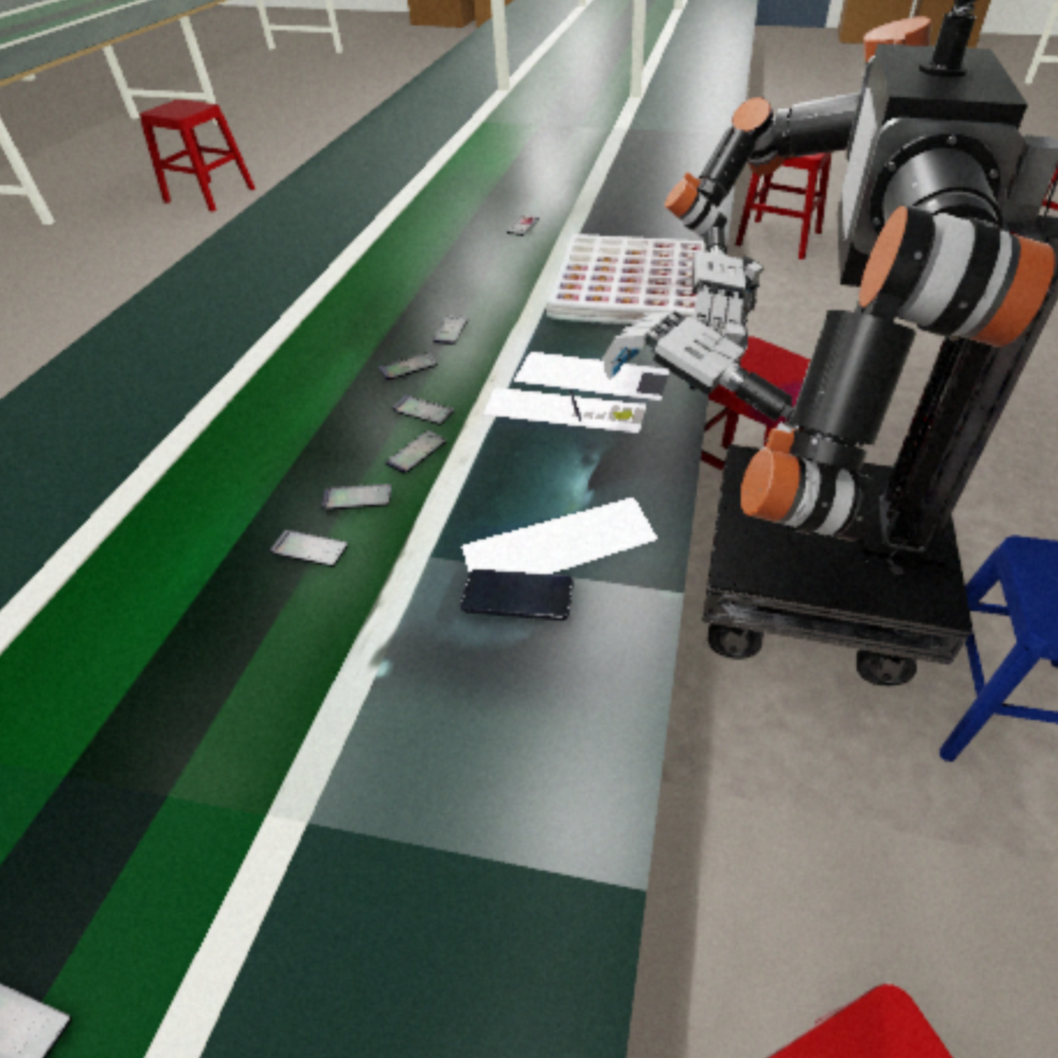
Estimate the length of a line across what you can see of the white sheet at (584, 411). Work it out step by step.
True size ≈ 31.0 cm
Edge pixels: (491, 400), (642, 418)
Size in the image = √((642 − 491)² + (418 − 400)²) = 152 px
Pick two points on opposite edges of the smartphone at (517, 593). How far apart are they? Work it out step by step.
True size ≈ 16.4 cm
Edge pixels: (465, 589), (571, 598)
Size in the image = √((571 − 465)² + (598 − 589)²) = 106 px
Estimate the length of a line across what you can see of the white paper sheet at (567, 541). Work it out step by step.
True size ≈ 30.9 cm
Edge pixels: (468, 570), (645, 520)
Size in the image = √((645 − 468)² + (570 − 520)²) = 184 px
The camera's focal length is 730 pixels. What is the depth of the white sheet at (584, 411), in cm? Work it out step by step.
Distance = focal length × true size ÷ size in the image = 730 × 31.0 ÷ 152 = 148.9 cm
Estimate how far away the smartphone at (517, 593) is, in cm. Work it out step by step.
Distance = focal length × true size ÷ size in the image = 730 × 16.4 ÷ 106 = 112.9 cm
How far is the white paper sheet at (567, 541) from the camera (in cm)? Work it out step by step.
Distance = focal length × true size ÷ size in the image = 730 × 30.9 ÷ 184 = 122.6 cm
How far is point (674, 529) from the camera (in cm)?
122.5
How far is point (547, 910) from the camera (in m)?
0.808
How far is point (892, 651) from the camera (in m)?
1.655
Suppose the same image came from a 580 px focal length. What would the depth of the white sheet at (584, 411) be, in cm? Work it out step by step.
Distance = focal length × true size ÷ size in the image = 580 × 31.0 ÷ 152 = 118.3 cm
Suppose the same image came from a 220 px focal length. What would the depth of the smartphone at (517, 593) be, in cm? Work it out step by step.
Distance = focal length × true size ÷ size in the image = 220 × 16.4 ÷ 106 = 34.0 cm
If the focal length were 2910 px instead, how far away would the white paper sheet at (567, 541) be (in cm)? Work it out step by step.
Distance = focal length × true size ÷ size in the image = 2910 × 30.9 ÷ 184 = 488.7 cm
